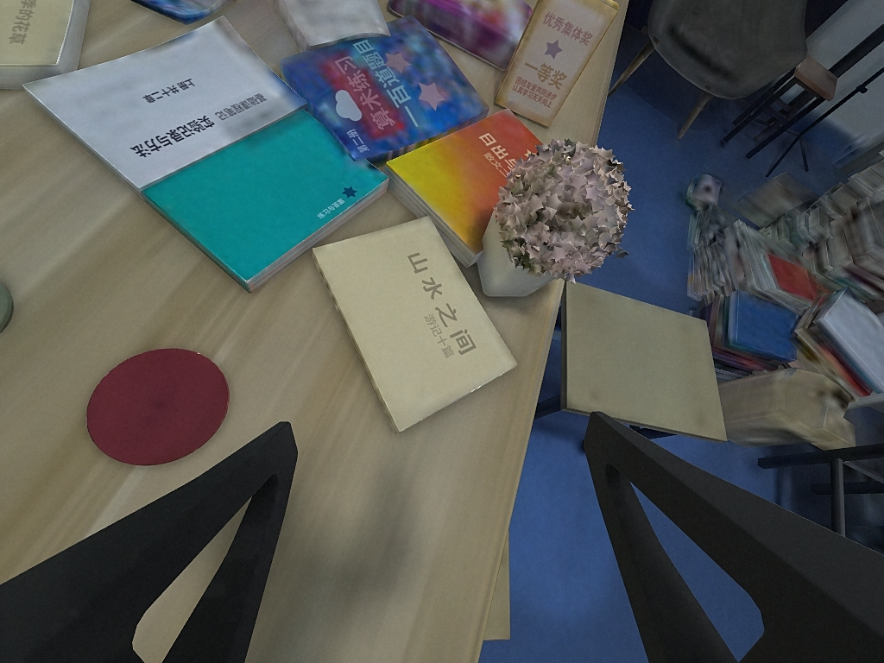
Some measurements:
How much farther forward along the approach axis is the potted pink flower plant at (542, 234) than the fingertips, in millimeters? 225
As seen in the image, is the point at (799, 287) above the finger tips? yes
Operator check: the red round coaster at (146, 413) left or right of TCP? left
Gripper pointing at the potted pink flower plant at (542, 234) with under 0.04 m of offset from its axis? no
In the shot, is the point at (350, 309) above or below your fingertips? above
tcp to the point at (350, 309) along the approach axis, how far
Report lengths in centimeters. 23.6
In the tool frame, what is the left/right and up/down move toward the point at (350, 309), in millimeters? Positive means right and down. (-80, 74)
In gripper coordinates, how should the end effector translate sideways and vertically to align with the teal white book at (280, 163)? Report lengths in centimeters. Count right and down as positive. (-15.7, -4.0)
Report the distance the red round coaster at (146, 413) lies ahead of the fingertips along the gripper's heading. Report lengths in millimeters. 138
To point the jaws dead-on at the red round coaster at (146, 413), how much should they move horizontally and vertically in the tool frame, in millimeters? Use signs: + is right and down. (-218, 112)
